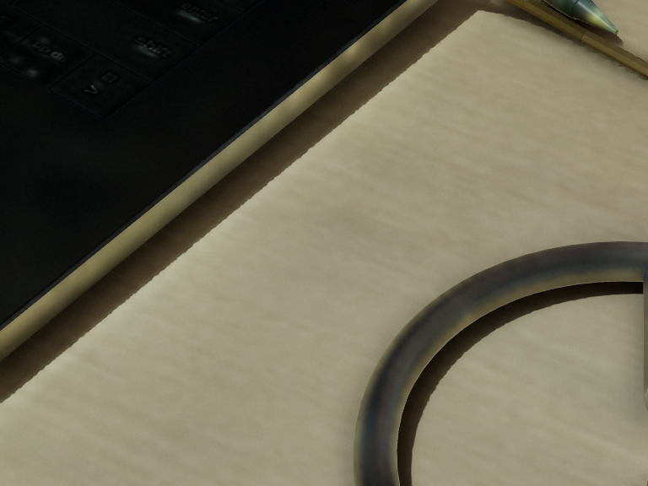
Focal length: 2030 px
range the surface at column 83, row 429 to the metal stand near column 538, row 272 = 4.5 inches.
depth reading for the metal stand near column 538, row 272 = 19.1 inches.
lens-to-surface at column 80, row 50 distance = 20.8 inches.
